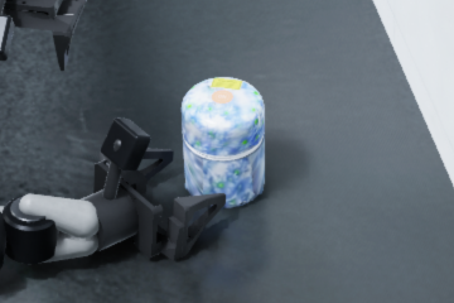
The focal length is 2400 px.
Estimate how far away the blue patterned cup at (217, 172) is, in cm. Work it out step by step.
Actual span ≈ 8.5 cm
Endpoints: (185, 174), (264, 170)
Span in pixels = √((264 − 185)² + (174 − 170)²) = 79 px
Depth = focal length × actual span ÷ span in pixels = 2400 × 8.5 ÷ 79 = 258.2 cm
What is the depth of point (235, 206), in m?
2.58
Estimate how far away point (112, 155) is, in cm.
246.0
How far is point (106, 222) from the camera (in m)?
2.47
